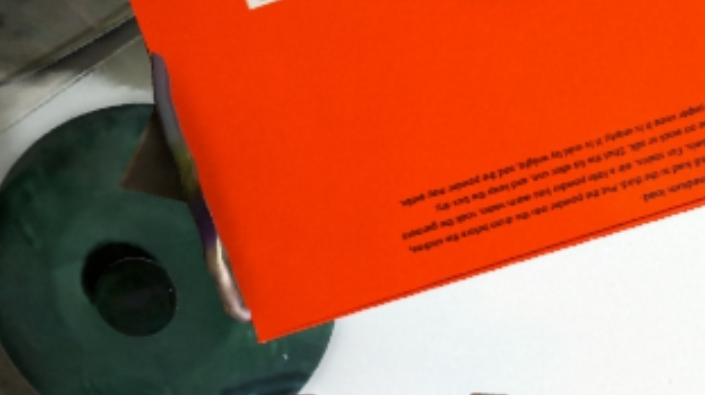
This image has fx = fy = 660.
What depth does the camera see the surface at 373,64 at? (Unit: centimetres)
17.5 cm
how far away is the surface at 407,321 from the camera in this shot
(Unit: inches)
18.6 in
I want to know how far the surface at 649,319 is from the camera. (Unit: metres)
0.440 m
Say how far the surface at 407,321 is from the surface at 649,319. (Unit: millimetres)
170 mm
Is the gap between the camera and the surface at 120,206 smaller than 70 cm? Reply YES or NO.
YES
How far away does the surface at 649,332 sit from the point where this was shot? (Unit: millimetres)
442 mm
